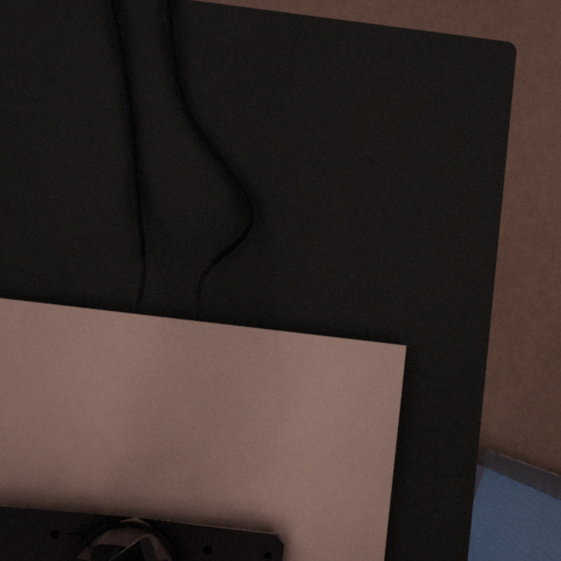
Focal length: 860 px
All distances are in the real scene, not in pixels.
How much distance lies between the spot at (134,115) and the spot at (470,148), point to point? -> 24.2cm
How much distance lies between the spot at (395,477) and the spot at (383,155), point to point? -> 22.8cm
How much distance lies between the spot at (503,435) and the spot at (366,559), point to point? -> 78.4cm
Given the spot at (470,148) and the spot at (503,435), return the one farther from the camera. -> the spot at (503,435)
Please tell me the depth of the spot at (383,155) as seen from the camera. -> 61.8cm
